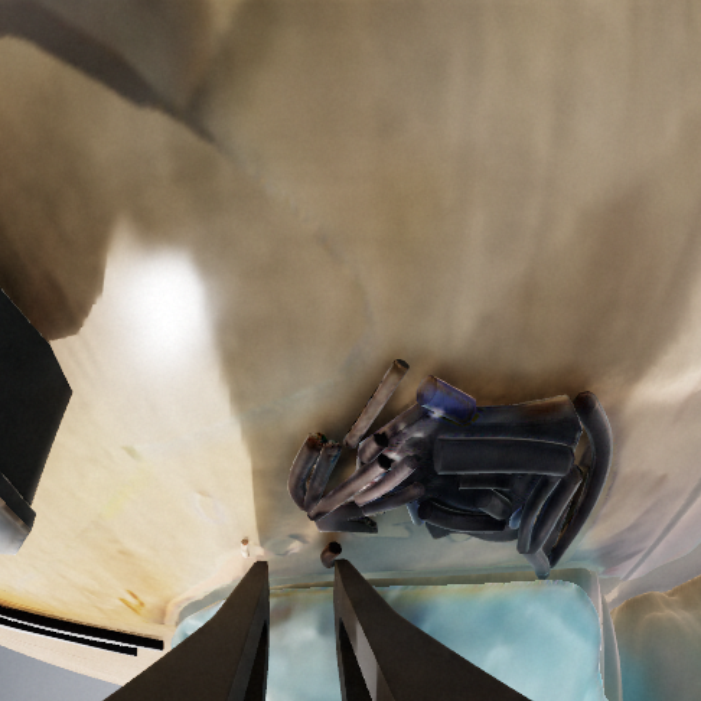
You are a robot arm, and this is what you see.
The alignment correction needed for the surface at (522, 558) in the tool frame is 7.3 cm to the right and 1.1 cm down.
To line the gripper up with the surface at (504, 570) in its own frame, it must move 1.9 cm down.
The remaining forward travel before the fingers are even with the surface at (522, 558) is 1.4 cm.
